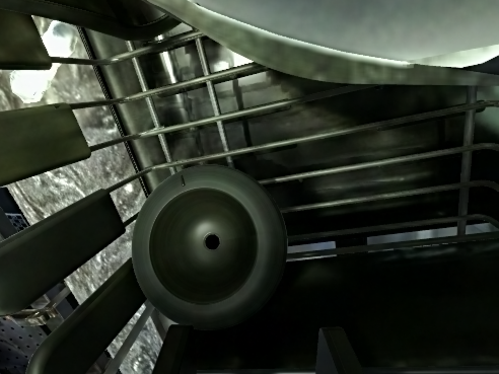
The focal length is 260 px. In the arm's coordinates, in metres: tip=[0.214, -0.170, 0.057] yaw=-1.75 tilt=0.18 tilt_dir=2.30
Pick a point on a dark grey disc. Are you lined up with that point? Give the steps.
Dark grey disc: pixel (194, 274)
Going straight down, the gripper lands at: (264, 246)
Offset right in the picture ≈ -0.040 m
Offset up in the picture ≈ -0.026 m
Picture right, in the arm's axes = (cos(yaw), sin(yaw)) = (cos(-1.75), sin(-1.75)) = (-0.178, -0.984)
Picture up, in the arm's axes = (-sin(yaw), cos(yaw)) = (0.984, -0.178)
Move = offset right × picture right + offset up × picture up = -0.040 × (-0.178, -0.984) + (-0.026) × (0.984, -0.178) = (-0.018, 0.044) m
New position = tip + move = (0.214, -0.170) + (-0.018, 0.044) = (0.196, -0.126) m
Length of the move = √((-0.018)² + 0.044²) = 0.048 m
Lined up (within 0.02 m)? 0.048 ≥ 0.02, so no
